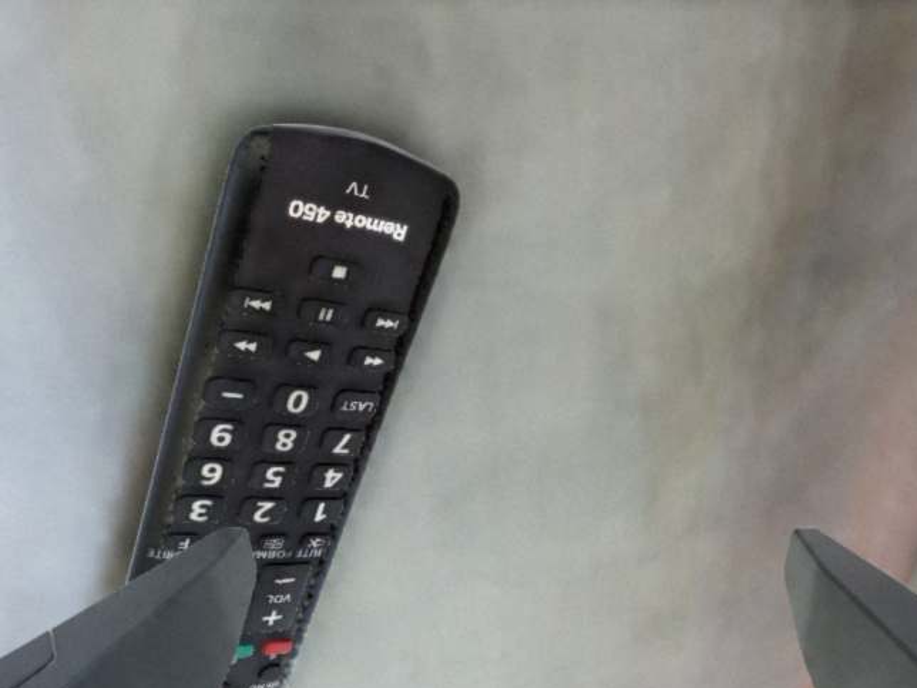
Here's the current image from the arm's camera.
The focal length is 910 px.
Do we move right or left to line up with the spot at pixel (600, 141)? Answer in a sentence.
It's right for the spot at pixel (600, 141).
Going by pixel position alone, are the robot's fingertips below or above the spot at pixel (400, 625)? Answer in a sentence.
The robot's fingertips appear above the spot at pixel (400, 625) in the picture.
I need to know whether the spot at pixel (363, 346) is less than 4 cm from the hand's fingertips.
No.
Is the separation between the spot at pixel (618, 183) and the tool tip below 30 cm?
Yes.
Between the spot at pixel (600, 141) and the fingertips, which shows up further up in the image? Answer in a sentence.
The spot at pixel (600, 141) is further up in the image.
